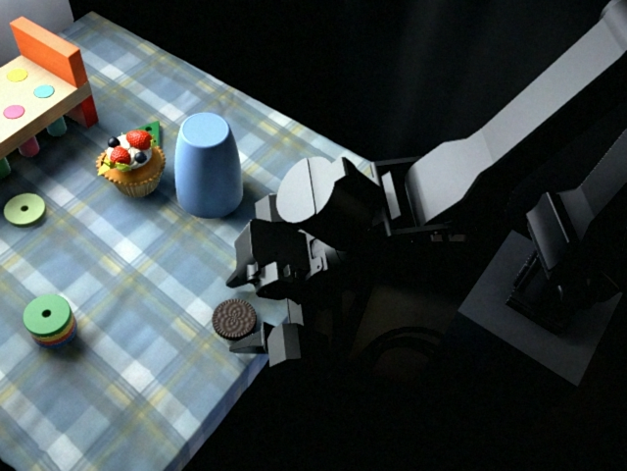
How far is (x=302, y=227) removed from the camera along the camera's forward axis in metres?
0.481

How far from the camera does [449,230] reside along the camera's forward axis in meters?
0.486

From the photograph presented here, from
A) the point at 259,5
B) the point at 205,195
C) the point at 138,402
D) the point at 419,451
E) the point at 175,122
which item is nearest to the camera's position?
the point at 138,402

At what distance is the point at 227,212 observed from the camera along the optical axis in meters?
0.720

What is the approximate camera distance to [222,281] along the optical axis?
67.3 centimetres

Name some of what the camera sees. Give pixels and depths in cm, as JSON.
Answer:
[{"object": "dark round disc", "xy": [230, 326], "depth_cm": 63.4}, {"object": "strawberry cupcake", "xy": [121, 164], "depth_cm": 67.0}, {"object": "wooden bench", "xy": [50, 91], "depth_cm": 72.1}]

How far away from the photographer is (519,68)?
1.024 metres

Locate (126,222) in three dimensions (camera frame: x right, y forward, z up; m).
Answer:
(-0.210, 0.705, 0.015)

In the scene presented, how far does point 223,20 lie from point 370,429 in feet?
2.974

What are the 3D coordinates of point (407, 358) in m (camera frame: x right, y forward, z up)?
(0.218, 1.461, -0.286)

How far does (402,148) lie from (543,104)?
826 mm

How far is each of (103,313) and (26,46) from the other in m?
0.334

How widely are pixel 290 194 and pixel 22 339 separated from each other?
1.063 feet

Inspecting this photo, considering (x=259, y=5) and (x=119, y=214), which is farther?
(x=259, y=5)

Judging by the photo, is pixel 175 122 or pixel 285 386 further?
pixel 285 386

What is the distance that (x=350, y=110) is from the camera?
1.289 meters

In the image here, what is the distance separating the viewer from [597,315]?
691 mm

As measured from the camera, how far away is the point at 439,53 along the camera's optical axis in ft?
3.473
